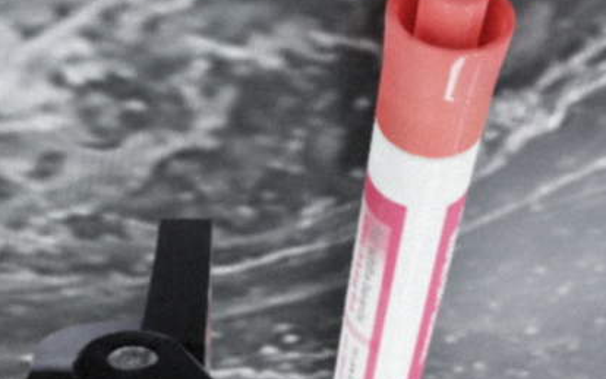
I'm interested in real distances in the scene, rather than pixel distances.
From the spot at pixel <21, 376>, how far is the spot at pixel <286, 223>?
7.7 cm
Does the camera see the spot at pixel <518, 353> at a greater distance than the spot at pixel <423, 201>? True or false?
true
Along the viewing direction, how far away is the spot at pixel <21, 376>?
26.4 cm
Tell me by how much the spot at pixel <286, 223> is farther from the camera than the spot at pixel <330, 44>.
3.2 cm
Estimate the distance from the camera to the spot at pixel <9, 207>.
22.3 cm
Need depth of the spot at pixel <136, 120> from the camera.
20.7 cm
